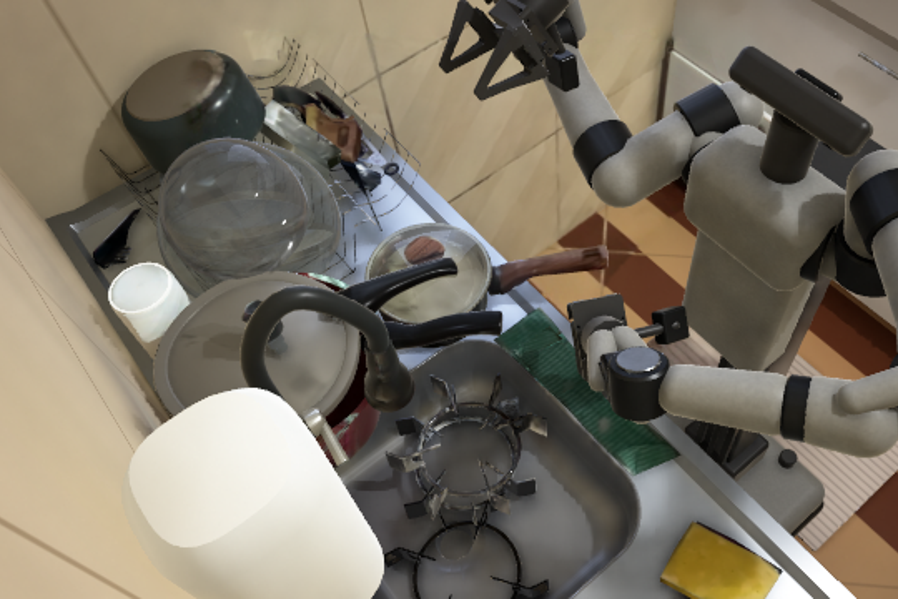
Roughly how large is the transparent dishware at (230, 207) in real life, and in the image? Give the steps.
Actual span ≈ 18.5 cm
Endpoints: (179, 156), (284, 261)
Apparent span = sqrt((284 - 179)^2 + (261 - 156)^2) = 148 px
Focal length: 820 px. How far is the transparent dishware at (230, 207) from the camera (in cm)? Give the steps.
Distance = focal length * actual span / apparent span = 820 * 18.5 / 148 = 102.5 cm
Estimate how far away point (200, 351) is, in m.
1.027
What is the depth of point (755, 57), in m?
0.938
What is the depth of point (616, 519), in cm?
117.6
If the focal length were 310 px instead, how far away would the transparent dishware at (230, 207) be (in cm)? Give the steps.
Distance = focal length * actual span / apparent span = 310 * 18.5 / 148 = 38.8 cm
